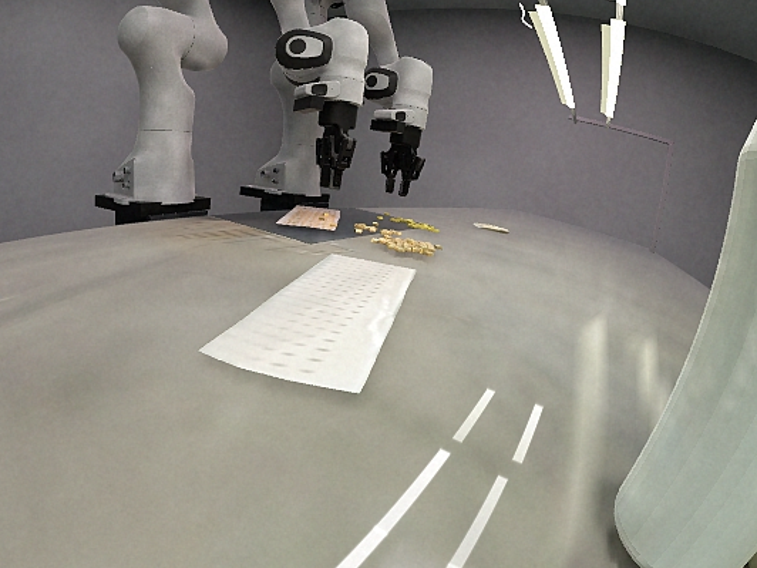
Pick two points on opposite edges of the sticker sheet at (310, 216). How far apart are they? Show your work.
Physical span ≈ 10.4 cm
Endpoints: (286, 214), (338, 220)
Span in pixels = √((338 - 286)² + (220 - 214)²) = 52 px
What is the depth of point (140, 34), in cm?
52.7
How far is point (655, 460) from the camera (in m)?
0.104
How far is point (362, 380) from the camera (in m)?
0.214
